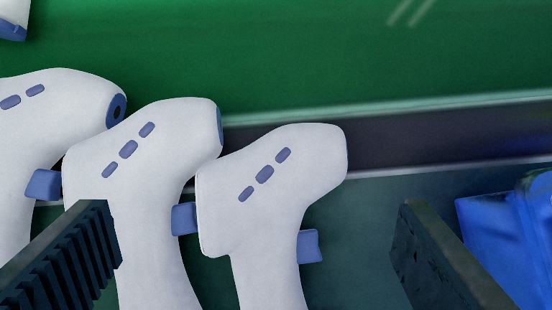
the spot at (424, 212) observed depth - 88 mm.
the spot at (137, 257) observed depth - 158 mm.
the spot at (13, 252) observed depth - 167 mm.
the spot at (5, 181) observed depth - 167 mm.
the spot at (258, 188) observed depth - 158 mm.
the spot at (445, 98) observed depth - 218 mm.
